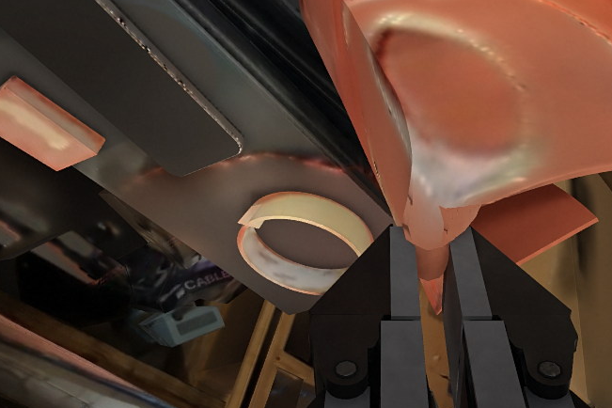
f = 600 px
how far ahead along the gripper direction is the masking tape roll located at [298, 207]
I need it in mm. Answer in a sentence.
The forward offset of the masking tape roll located at [298, 207] from the gripper's fingertips along the gripper's pointing direction is 238 millimetres.
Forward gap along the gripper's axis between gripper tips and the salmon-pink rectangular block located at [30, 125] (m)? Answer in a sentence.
The forward offset of the salmon-pink rectangular block located at [30, 125] from the gripper's fingertips along the gripper's pointing direction is 0.251 metres.
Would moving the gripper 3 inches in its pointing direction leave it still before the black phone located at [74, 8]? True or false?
true
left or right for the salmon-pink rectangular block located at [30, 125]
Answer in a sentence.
Compared with the jaws, the salmon-pink rectangular block located at [30, 125] is off to the left.
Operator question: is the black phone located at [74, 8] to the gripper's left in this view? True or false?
true
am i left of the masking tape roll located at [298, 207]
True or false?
false
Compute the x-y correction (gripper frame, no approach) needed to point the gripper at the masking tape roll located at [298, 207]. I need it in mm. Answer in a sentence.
Aligning the claw with the masking tape roll located at [298, 207] in the gripper frame takes 72 millimetres to the left and 108 millimetres down.
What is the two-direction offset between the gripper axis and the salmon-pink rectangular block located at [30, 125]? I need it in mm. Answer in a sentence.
Aligning the claw with the salmon-pink rectangular block located at [30, 125] in gripper coordinates takes 247 millimetres to the left and 53 millimetres down.
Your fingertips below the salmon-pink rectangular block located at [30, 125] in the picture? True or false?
True.
